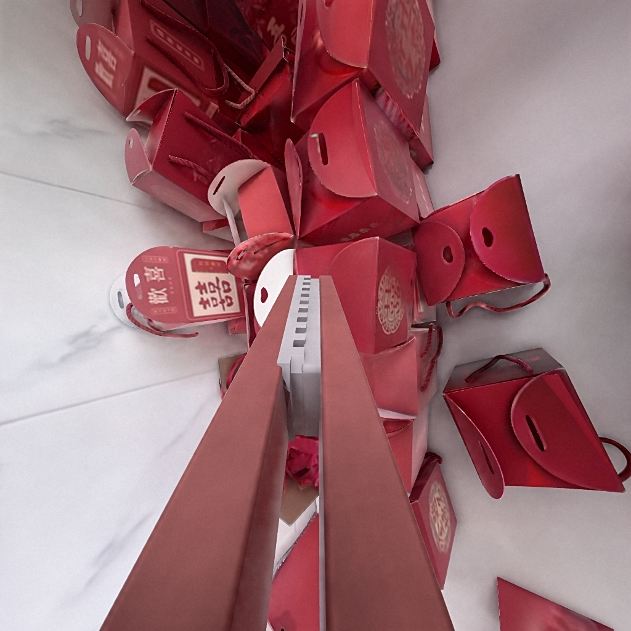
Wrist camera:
(1) Quick check: how far is the red gift box at pixel <511, 395> from the red gift packaging at pixel <269, 70>?
[A] 0.941 meters [B] 0.433 meters
Solution: B
(2) Quick check: how far is the spot at <600, 180> from the spot at <19, 453>?
[A] 1.251 meters [B] 2.523 meters [C] 0.620 meters
Solution: C
(3) Quick check: how far is the spot at <243, 205> from the spot at <150, 69>?
[A] 0.060 meters [B] 0.088 meters [C] 0.190 meters [D] 0.129 meters
Solution: C
(4) Quick check: how far is the spot at <593, 143> from the spot at <5, 622>?
[A] 0.165 meters [B] 0.711 meters [C] 0.342 meters
Solution: B
(5) What's the camera depth reading for the red gift packaging at pixel <269, 70>?
[A] 0.180 meters [B] 0.261 meters
Solution: B
